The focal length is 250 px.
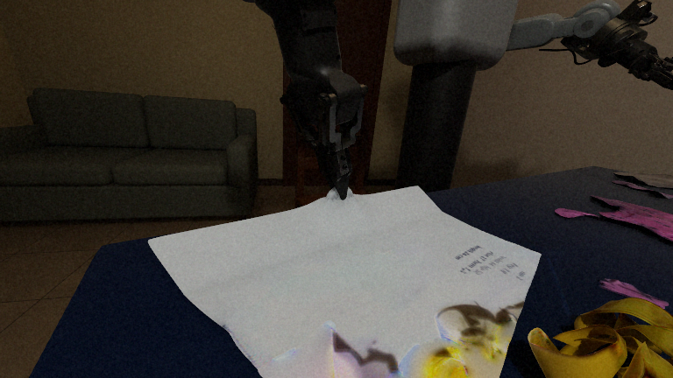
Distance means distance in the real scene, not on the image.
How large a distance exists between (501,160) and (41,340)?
7.959 ft

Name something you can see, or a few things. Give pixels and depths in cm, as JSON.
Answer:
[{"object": "beige cloth", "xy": [647, 178], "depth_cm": 66.3}, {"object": "pink spotted cloth", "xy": [656, 227], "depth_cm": 34.1}, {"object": "white paper", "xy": [306, 275], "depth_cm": 20.5}]

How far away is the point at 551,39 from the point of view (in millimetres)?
658

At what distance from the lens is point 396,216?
31.0 cm

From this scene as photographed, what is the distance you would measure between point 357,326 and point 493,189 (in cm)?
46.9

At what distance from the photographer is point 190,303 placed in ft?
0.57

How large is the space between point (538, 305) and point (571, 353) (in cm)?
5.8

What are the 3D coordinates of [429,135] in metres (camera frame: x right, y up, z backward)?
(0.198, 0.114, -0.527)

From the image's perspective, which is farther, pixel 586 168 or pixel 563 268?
pixel 586 168

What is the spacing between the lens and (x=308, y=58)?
0.19 meters

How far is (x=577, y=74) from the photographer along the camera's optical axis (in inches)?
48.39

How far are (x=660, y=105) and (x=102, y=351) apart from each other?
1664mm

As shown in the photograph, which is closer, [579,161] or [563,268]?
[563,268]

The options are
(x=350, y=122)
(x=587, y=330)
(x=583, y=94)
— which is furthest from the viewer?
(x=583, y=94)

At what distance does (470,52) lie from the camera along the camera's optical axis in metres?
0.46

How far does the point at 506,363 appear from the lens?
0.15 meters

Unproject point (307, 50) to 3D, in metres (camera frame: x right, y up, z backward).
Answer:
(-0.022, 0.106, -0.190)

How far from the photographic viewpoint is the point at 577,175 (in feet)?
2.30
